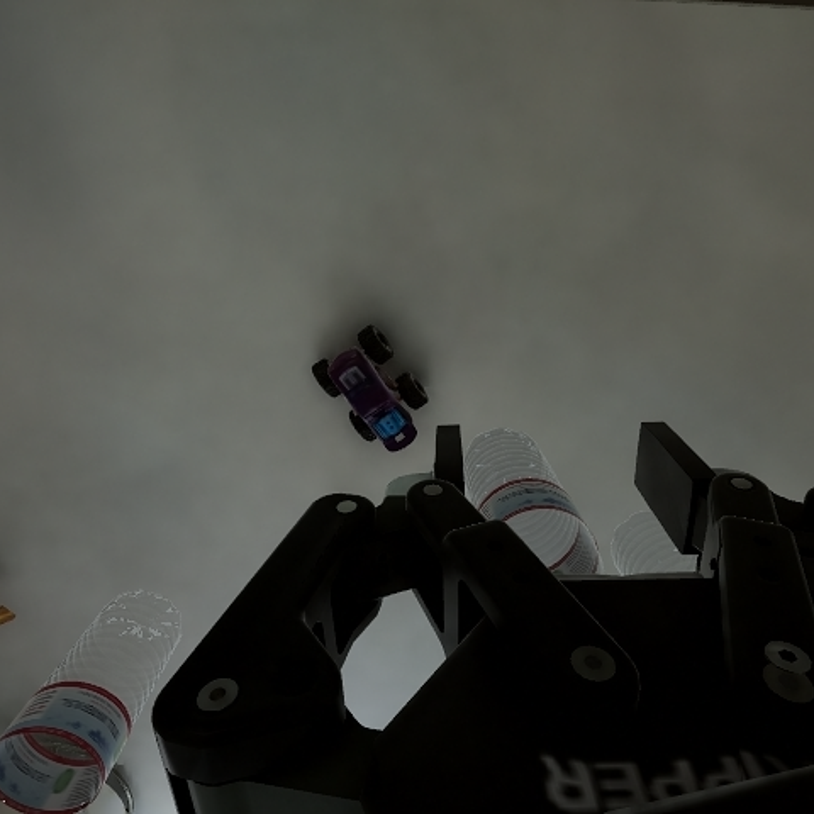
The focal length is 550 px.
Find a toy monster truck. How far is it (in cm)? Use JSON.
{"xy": [363, 399], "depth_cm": 35.5}
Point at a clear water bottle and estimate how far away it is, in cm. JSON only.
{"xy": [111, 679], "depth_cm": 35.6}
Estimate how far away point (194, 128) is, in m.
0.346
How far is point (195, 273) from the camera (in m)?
0.371
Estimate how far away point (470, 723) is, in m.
0.070
